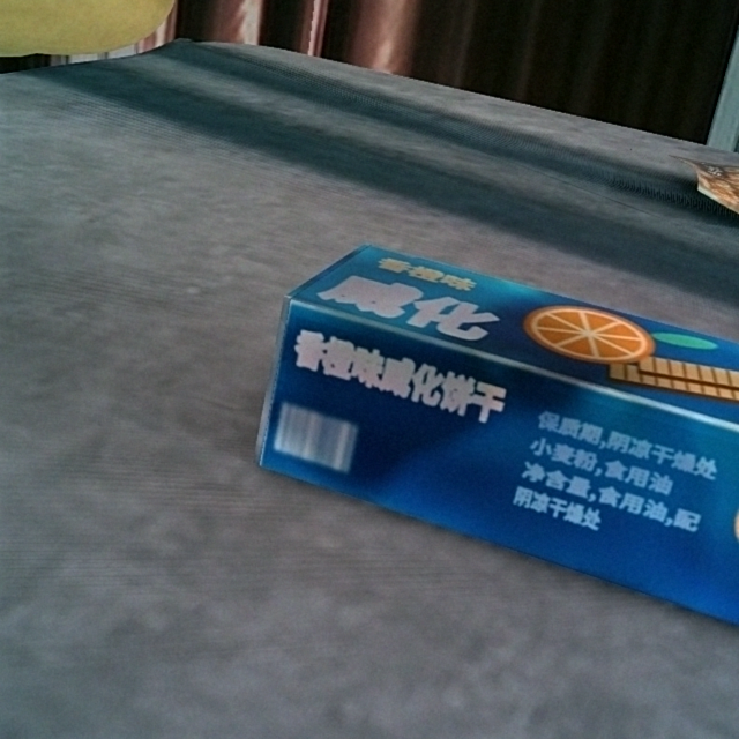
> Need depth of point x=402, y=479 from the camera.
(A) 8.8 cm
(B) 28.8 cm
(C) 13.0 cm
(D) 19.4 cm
(B) 28.8 cm
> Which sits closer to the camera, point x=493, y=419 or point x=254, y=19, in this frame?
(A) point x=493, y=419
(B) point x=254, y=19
(A) point x=493, y=419
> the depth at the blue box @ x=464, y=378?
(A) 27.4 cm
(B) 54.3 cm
(A) 27.4 cm
